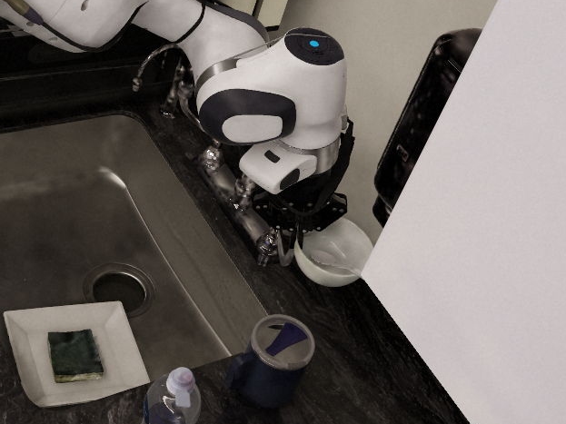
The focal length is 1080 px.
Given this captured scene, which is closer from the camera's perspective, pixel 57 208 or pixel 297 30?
pixel 297 30

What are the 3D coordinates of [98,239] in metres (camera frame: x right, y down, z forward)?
(-0.314, 0.047, 1.848)

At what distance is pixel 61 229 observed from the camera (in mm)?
1840

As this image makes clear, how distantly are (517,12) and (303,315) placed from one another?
881 millimetres

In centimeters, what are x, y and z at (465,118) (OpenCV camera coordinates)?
(15.6, -8.0, 92.0)

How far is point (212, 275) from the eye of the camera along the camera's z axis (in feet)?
5.745

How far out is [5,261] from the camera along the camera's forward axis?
5.764 feet

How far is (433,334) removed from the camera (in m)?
1.015

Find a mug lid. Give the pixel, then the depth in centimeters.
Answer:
(283, 341), 147.7 centimeters

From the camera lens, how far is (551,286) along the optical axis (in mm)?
876

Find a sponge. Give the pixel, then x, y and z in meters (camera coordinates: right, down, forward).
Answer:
(72, 358), at (-0.316, 0.220, 1.626)

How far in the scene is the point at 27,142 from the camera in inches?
71.18

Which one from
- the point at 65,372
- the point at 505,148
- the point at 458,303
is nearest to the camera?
the point at 505,148

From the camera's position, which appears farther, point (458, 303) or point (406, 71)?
point (406, 71)

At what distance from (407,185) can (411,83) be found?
0.494m

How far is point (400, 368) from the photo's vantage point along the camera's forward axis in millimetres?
1595

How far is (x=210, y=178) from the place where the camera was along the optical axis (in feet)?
5.874

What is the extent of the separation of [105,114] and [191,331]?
0.406 metres

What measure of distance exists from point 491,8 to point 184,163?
26.53 inches
